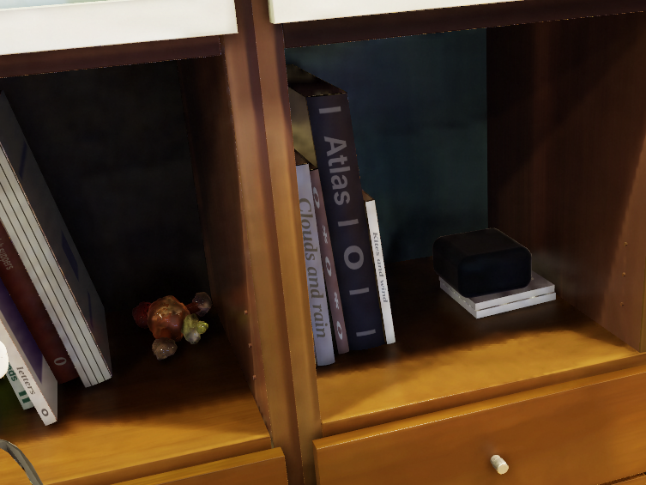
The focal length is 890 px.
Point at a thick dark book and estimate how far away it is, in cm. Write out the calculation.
Pixel: (320, 124)
Endpoints: (313, 75), (355, 350)
Size in the image = √((355 - 313)² + (350 - 75)²) = 278 px
True size ≈ 28.0 cm
Depth = focal length × true size / size in the image = 890 × 28.0 / 278 = 89.6 cm
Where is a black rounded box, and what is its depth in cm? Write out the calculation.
Pixel: (508, 258)
Endpoints: (434, 270), (531, 254)
Size in the image = √((531 - 434)² + (270 - 254)²) = 98 px
True size ≈ 11.9 cm
Depth = focal length × true size / size in the image = 890 × 11.9 / 98 = 108.1 cm
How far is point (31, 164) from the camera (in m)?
0.927
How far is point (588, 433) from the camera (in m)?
0.881
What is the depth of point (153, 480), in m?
0.757
